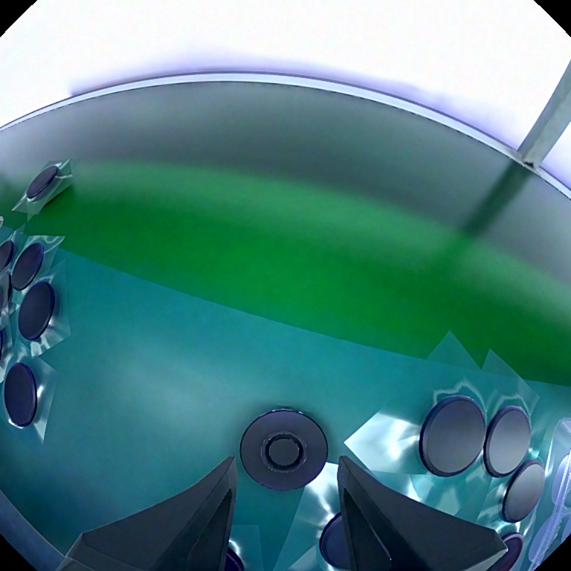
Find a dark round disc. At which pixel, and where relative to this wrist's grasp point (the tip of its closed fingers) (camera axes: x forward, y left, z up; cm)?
(27, 380), offset (4.8, 23.4, -0.7)

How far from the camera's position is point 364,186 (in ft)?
0.817

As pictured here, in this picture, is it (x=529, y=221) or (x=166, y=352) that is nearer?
(x=166, y=352)

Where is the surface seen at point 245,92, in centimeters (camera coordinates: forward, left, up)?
(35.0, 6.7, 32.3)

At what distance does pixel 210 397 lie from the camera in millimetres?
162

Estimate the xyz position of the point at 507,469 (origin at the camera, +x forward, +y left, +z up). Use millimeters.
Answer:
(117, -180, -150)

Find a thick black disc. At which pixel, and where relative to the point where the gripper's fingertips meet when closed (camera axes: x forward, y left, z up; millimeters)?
[272,447], offset (45, 9, -20)

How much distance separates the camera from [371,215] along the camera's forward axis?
232 millimetres

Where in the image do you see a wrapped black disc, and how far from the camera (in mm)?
(424,436), 139 mm

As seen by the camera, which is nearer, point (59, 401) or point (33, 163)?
point (59, 401)

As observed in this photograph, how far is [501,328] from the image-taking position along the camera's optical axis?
184mm

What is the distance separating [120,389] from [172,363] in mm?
50

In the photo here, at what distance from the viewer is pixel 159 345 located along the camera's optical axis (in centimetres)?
17.6

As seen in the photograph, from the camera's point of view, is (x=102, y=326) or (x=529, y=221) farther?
(x=529, y=221)

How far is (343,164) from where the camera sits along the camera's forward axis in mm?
264

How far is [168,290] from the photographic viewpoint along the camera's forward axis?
19.5cm

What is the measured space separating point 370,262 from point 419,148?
220 millimetres

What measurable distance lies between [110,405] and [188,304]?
10.4 cm

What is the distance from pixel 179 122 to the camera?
0.309 meters

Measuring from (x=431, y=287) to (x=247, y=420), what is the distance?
18.0 cm
